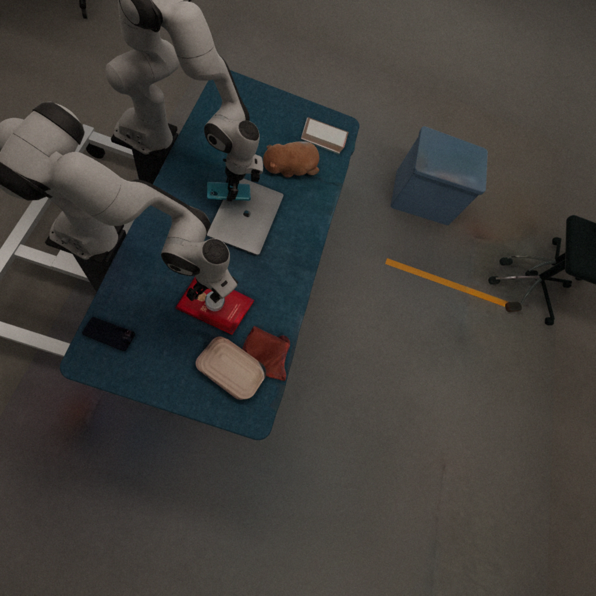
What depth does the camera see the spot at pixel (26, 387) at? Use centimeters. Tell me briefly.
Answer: Somewhere near 197 cm.
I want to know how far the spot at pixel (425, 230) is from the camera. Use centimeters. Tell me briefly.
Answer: Roughly 275 cm from the viewpoint.
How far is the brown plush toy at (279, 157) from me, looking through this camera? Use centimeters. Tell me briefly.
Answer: Looks like 172 cm.
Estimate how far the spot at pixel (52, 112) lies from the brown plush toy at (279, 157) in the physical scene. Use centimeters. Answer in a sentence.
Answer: I'd say 96 cm.
